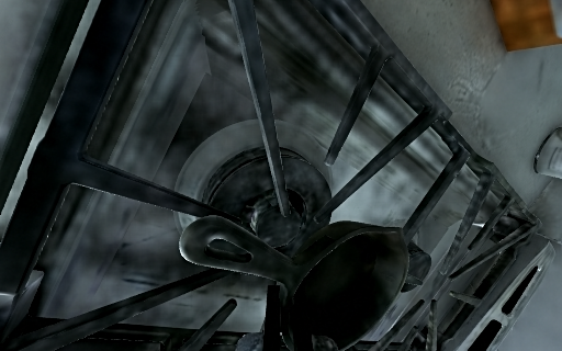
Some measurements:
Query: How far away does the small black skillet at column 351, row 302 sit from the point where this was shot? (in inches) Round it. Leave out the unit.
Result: 6
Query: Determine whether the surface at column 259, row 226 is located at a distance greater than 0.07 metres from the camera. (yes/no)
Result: Yes.
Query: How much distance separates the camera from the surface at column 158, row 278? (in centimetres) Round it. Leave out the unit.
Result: 21
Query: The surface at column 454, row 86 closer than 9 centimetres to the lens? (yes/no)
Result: No.
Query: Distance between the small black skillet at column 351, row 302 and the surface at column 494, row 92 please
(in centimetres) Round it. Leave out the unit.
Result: 28
